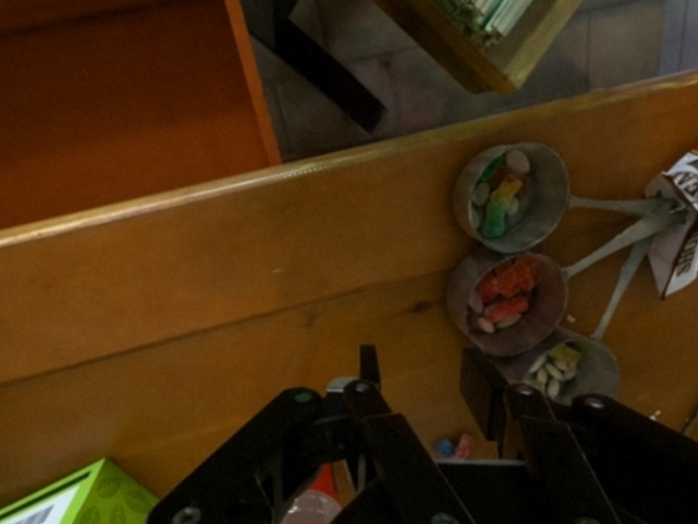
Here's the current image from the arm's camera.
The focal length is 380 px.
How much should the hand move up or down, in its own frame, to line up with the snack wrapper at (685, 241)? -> In the wrist view, the vertical jog that puts the tool tip in line with the snack wrapper at (685, 241) is 4.6cm up.
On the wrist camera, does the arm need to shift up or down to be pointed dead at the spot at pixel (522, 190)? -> For the fingers to point right at the spot at pixel (522, 190), the wrist-cam view says move up.
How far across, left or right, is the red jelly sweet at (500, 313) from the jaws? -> To line the gripper up with the red jelly sweet at (500, 313), it needs to move 7.5cm to the right.
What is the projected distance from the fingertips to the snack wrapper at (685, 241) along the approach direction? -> The along-axis distance from the fingertips to the snack wrapper at (685, 241) works out to 8.6cm.
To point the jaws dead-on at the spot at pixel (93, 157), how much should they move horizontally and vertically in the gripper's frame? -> To face the spot at pixel (93, 157) head-on, the hand should translate 31.6cm to the left and 11.6cm up.
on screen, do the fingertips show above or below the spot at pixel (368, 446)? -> The fingertips appear above the spot at pixel (368, 446) in the photo.
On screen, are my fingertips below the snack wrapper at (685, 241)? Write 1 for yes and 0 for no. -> 1.
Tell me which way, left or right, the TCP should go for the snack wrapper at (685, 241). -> The snack wrapper at (685, 241) lies to the gripper's right.
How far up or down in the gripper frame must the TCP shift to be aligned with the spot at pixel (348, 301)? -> Measured in the wrist cam image, the spot at pixel (348, 301)'s vertical distance from the end effector's aim line is 0.5cm up.
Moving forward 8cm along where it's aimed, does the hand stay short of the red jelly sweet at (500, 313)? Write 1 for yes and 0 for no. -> 1
